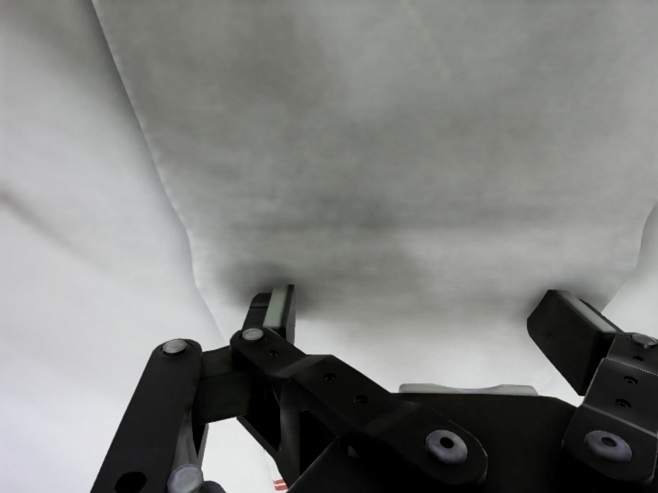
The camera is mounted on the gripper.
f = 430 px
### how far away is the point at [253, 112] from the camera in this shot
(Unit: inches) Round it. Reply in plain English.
Along the camera's viewing axis, the point at [253, 112] is 4 inches out.

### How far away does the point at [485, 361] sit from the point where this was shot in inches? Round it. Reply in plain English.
Looking through the camera, the point at [485, 361] is about 7 inches away.

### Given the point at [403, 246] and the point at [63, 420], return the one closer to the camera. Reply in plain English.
Depth-wise, of the point at [403, 246] and the point at [63, 420], the nearer is the point at [403, 246].

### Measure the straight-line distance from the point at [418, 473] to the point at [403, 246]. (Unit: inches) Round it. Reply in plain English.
Going straight from the point at [418, 473] to the point at [403, 246] covers 3 inches.

